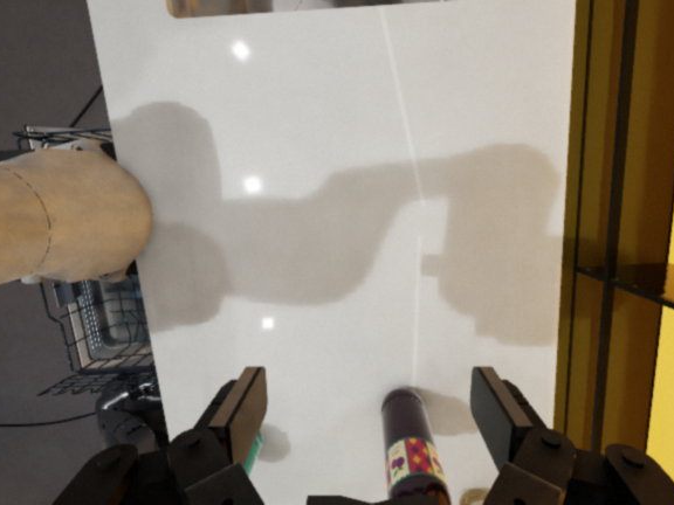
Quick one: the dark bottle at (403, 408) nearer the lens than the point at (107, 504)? No.
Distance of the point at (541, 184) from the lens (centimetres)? ~40.9 centimetres.
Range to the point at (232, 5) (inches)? ~22.9 inches.
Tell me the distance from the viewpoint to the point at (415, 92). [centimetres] ~40.3 centimetres.
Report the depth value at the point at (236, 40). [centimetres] ~41.0 centimetres.
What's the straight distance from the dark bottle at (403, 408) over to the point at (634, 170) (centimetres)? ~42.1 centimetres.
